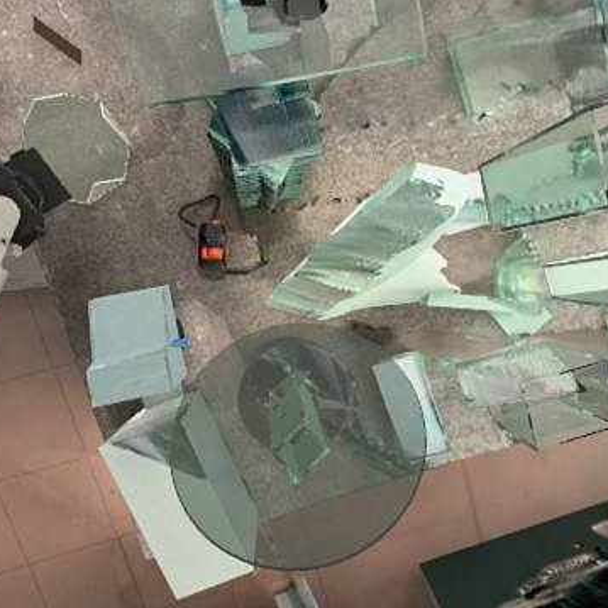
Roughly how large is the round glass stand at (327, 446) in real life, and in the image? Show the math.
Real span ≈ 28.3 cm
Endpoints: (169, 446), (426, 446)
Span in the image = 426 - 169 = 257 px
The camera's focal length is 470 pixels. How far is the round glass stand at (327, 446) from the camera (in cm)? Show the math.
Depth = focal length * real span / span in the image = 470 * 28.3 / 257 = 51.8 cm
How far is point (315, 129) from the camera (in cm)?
49.7
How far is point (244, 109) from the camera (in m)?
0.485
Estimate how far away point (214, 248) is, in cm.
66.8
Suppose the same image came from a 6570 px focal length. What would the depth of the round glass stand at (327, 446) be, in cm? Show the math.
Depth = focal length * real span / span in the image = 6570 * 28.3 / 257 = 723.5 cm
